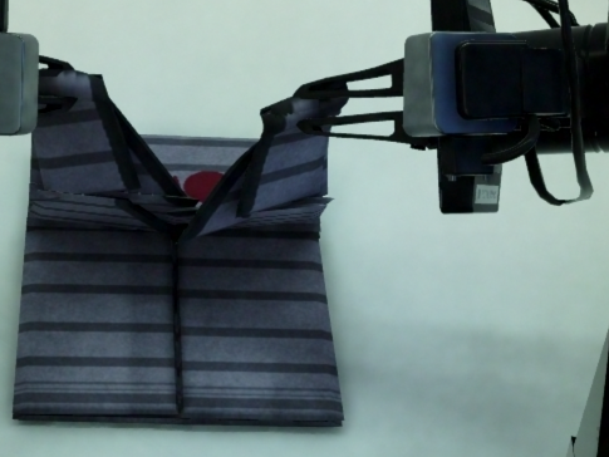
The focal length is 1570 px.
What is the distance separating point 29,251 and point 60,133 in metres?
0.111

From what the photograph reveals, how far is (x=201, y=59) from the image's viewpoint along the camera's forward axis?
1046mm

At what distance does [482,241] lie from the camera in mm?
933

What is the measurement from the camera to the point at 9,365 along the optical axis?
815 mm

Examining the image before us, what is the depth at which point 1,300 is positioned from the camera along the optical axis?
85.1 centimetres

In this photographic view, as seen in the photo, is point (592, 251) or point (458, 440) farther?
point (592, 251)

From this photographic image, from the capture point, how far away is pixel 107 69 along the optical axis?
102.6cm

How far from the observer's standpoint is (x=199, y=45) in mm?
1058

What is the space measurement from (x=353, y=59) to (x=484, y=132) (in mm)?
426

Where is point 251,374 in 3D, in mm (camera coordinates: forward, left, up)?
(816, 27, -76)

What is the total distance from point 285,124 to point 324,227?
0.566 feet

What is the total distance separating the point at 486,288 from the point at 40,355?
0.850 ft

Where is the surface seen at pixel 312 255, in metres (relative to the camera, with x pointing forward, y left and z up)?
(0.893, -0.004, -0.015)

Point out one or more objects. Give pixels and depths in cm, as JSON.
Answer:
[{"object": "shirt", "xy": [210, 244], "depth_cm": 89.0}]

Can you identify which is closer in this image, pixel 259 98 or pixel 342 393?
pixel 342 393

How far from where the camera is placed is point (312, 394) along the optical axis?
31.89 inches

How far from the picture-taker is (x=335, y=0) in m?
1.119

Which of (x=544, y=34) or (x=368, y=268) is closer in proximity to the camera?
(x=544, y=34)
